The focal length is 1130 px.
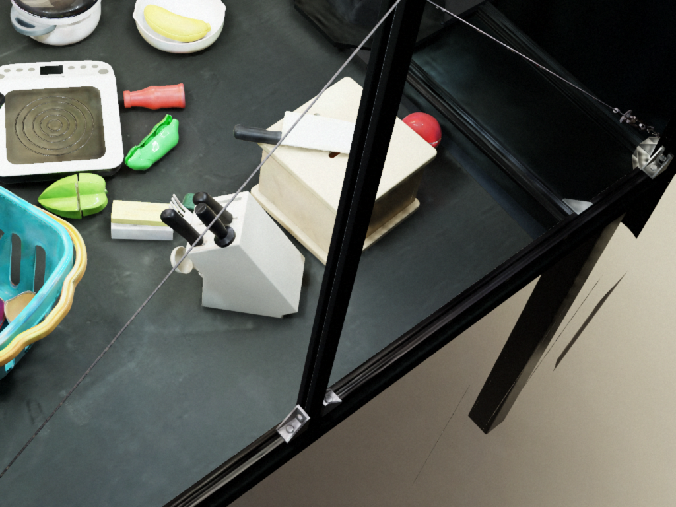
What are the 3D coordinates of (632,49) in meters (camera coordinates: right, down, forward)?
(0.368, -0.255, 1.406)

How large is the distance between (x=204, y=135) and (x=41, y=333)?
407 millimetres

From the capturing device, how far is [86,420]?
1.180 metres

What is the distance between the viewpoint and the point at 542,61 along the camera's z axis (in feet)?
5.006

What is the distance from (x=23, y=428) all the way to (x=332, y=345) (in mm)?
349

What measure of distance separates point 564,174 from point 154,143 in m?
0.520

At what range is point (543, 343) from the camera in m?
1.810

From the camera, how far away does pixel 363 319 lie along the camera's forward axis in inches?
50.76

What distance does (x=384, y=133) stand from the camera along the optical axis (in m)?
0.801

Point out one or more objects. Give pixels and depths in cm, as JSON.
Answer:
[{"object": "green toy food", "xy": [88, 193], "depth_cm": 129.4}]

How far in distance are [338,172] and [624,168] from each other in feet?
1.397

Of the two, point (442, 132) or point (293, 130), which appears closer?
point (293, 130)

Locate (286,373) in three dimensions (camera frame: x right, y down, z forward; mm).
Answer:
(-56, 133, 1239)

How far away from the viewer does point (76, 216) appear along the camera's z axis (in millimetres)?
1311

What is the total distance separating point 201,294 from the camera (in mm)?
1280

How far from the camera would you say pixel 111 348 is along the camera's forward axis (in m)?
1.229

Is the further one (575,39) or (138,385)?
(575,39)

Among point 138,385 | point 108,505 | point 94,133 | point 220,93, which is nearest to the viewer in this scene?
point 108,505
